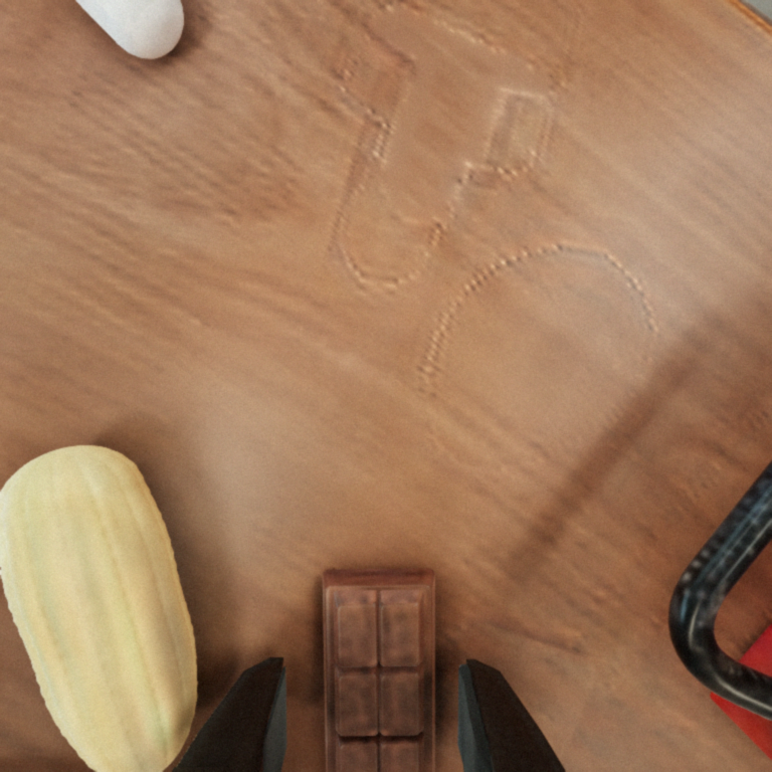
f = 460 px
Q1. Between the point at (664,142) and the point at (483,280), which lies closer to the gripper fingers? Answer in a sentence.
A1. Go with the point at (483,280).

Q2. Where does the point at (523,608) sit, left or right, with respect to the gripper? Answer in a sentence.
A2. Pretty sure it's right.

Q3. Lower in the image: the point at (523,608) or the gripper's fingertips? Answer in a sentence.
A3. In the image, the gripper's fingertips appear lower than the point at (523,608).

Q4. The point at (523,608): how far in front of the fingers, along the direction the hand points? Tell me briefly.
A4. About 7 mm.

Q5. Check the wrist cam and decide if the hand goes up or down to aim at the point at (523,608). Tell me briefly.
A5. Up.

